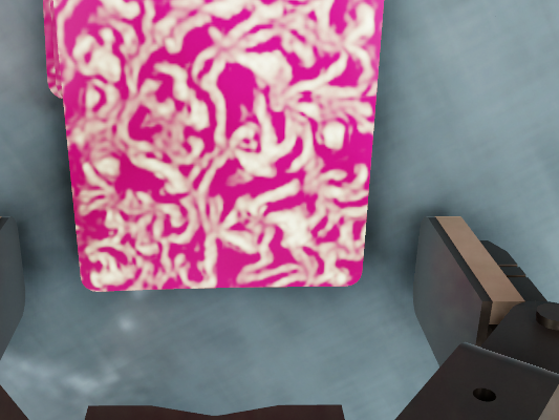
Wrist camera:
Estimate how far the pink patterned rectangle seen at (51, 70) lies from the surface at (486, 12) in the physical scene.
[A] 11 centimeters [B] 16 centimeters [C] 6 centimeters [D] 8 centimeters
[D]
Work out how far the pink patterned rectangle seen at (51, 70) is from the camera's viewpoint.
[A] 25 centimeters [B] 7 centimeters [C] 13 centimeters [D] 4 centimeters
[C]
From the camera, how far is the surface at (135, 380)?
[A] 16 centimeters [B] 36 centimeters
[A]
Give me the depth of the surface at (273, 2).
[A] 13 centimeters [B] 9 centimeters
[A]
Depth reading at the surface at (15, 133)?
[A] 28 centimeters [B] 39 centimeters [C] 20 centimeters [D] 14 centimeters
[D]
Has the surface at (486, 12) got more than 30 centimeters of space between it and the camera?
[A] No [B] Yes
[A]
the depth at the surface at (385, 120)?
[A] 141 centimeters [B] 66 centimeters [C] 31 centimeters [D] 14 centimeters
[D]
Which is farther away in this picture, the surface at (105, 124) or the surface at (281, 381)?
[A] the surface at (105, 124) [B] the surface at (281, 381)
[B]
